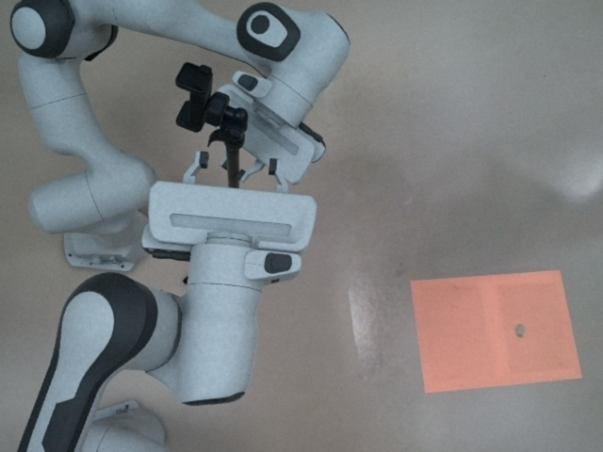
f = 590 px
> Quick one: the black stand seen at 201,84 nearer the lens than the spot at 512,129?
Yes
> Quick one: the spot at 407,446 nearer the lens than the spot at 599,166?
Yes
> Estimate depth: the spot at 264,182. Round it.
Roughly 1.6m
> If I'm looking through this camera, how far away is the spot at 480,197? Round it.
Roughly 1.6m
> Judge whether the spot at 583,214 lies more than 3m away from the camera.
No
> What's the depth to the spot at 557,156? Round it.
Roughly 1.7m
